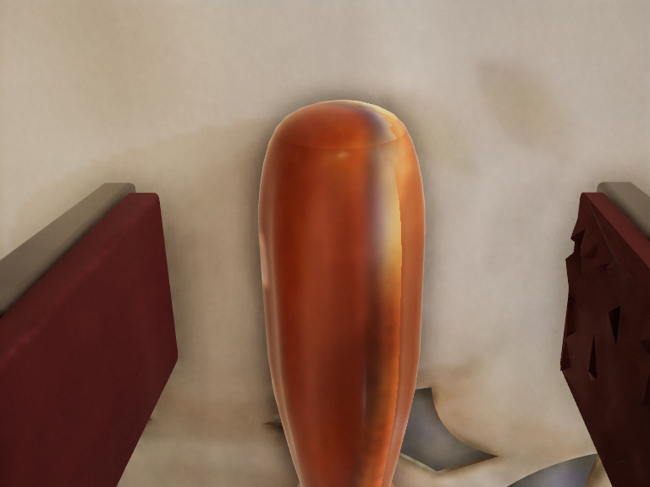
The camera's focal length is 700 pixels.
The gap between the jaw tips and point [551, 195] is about 1 inch.
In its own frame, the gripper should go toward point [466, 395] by 1 inch to the right and 1 inch down.
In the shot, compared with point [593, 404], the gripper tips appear higher.
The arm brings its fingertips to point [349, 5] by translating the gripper 0 inches to the left, 1 inch up and 1 inch forward.
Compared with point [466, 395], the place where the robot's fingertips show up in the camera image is higher.
